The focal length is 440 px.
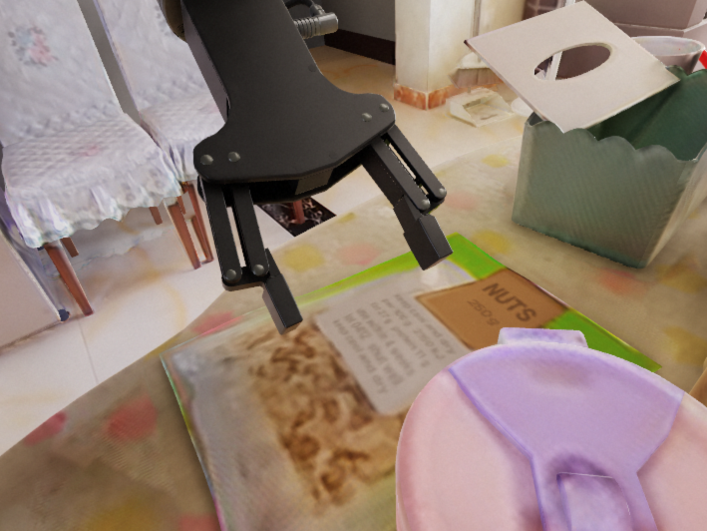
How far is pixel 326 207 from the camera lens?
1915 mm

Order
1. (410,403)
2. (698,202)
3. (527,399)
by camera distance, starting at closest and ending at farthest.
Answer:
(527,399) → (410,403) → (698,202)

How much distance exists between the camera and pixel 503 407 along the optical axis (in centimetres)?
10.5

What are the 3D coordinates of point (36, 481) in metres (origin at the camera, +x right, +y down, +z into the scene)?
(-0.163, 0.111, 0.219)

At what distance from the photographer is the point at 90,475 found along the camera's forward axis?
0.220m

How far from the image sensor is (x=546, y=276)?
317 millimetres

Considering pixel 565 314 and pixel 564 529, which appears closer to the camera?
pixel 564 529

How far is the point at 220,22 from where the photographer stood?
0.186 m

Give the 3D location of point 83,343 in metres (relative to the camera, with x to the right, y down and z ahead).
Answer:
(-0.855, 0.247, 1.361)

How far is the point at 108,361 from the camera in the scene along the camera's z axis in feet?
4.252

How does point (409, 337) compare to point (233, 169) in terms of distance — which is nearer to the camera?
point (233, 169)

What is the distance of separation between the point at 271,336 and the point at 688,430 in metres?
0.204

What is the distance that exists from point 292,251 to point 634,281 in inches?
9.78

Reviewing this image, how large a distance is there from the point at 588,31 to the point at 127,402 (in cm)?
45.9

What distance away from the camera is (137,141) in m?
1.358

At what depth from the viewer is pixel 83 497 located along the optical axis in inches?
8.32

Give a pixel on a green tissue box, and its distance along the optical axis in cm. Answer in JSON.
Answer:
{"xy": [668, 139], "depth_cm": 40.7}

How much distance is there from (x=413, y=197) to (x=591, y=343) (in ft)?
0.485
